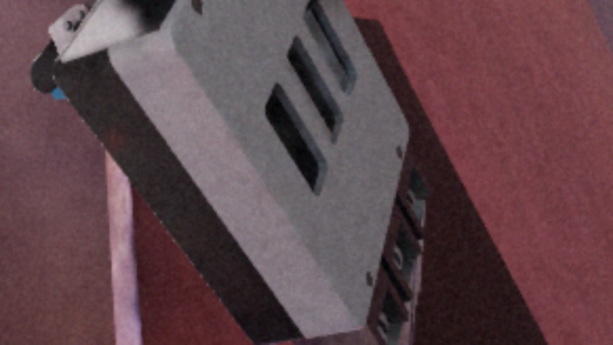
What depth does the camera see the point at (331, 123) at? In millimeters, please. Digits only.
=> 341
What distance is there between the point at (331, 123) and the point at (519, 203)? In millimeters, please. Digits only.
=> 750
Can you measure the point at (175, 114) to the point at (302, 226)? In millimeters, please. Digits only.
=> 49
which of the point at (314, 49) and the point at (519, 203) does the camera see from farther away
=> point at (519, 203)
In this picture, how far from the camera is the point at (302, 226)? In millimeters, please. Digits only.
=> 283
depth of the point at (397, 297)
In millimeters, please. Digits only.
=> 334
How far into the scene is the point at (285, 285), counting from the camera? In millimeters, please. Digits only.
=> 295
